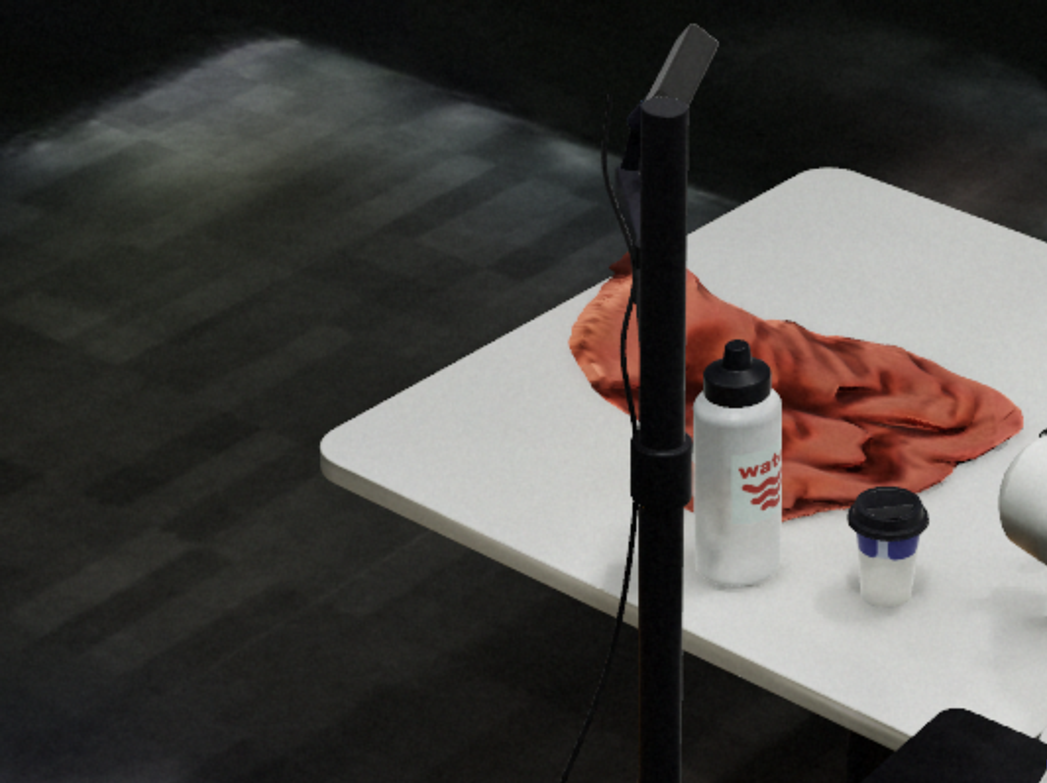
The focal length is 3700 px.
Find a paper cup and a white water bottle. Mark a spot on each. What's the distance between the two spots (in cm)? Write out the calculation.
Paper cup: pixel (879, 570), depth ≈ 368.1 cm
White water bottle: pixel (745, 450), depth ≈ 366.1 cm
Difference in the image plane ≈ 17.9 cm
Depth difference = 368.1 - 366.1 = 2.0 cm
Total distance = √(difference in the image plane² + depth difference²) = √(17.9² + 2.0²) = 18.0 cm
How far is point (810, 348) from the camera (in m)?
4.145
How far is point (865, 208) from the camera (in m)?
4.464
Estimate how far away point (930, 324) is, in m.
4.214
